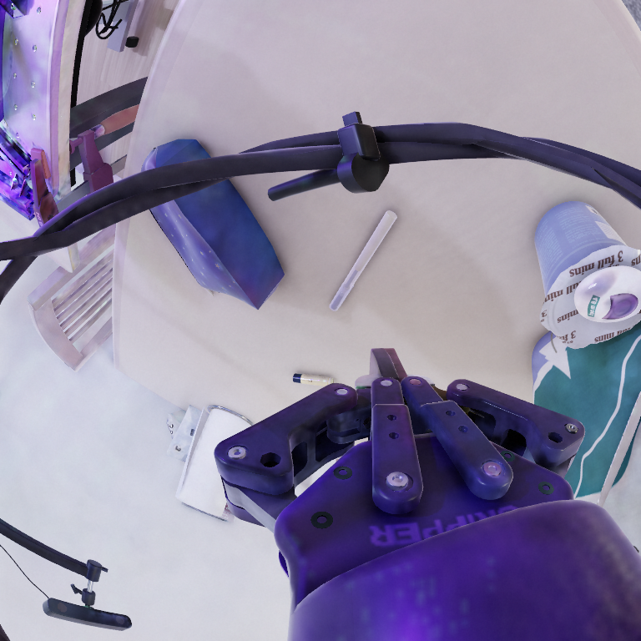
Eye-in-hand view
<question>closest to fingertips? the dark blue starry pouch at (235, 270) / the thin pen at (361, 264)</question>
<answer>the thin pen</answer>
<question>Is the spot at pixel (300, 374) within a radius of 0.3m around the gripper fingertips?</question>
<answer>no</answer>
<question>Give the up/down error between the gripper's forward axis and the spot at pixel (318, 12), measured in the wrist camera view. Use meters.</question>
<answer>0.229m up</answer>
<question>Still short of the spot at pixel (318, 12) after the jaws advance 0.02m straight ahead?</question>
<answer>yes</answer>
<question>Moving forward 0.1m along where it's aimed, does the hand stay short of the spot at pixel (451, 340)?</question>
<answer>yes</answer>
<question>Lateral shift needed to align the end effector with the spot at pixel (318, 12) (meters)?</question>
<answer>0.035m left</answer>
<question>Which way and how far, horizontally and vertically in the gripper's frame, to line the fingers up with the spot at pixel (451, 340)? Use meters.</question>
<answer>0.122m right, 0.056m down</answer>
